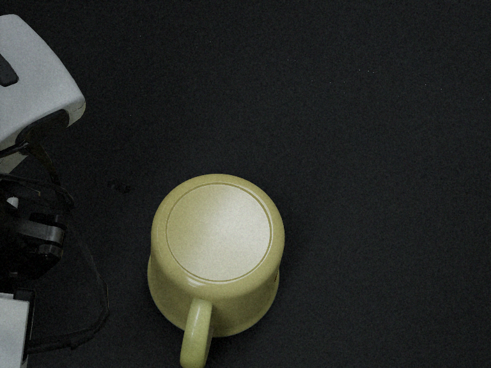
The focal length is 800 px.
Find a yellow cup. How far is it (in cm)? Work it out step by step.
Location: (215, 295)
Edges: (204, 365), (224, 174)
Span in the image = √((224 - 204)² + (365 - 174)²) = 192 px
Real span ≈ 12.9 cm
Depth = focal length × real span / span in the image = 800 × 12.9 / 192 = 53.8 cm
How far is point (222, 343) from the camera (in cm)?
56.7
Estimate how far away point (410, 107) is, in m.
0.658
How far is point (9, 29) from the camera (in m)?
0.406
